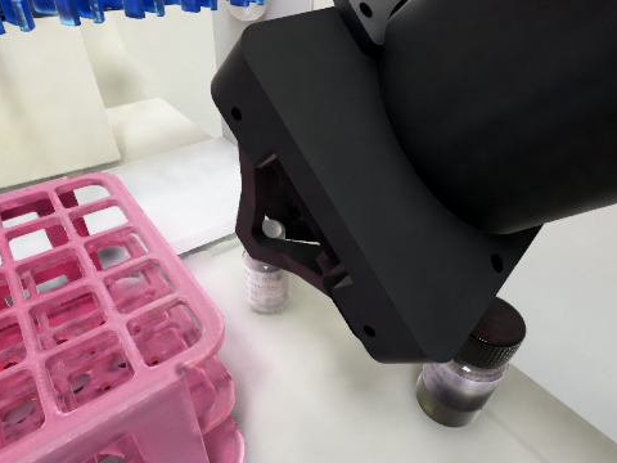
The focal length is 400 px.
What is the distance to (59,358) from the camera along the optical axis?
0.10m

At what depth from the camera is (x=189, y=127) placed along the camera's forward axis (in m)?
0.35

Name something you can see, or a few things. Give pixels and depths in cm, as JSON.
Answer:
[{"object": "pink tube rack", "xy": [179, 400], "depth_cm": 9.8}]

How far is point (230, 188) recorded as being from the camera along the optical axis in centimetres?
25.3

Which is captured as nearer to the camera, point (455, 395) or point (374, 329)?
point (374, 329)

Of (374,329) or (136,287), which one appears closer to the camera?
(374,329)

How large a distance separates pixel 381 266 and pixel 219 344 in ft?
0.18

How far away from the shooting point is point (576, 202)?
0.238 ft

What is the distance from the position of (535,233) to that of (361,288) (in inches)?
2.13

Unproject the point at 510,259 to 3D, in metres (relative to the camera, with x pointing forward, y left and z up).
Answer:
(0.090, -0.043, -0.006)

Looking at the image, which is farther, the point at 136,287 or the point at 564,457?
the point at 136,287

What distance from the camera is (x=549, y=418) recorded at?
0.17m

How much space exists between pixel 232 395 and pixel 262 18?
192 millimetres

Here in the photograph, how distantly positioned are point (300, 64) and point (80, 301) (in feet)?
0.56

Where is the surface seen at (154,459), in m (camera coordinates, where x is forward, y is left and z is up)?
(0.103, 0.040, -0.059)

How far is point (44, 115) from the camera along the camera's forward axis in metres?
0.26

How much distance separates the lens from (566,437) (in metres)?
0.16

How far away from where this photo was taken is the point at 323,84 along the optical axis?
0.232 ft
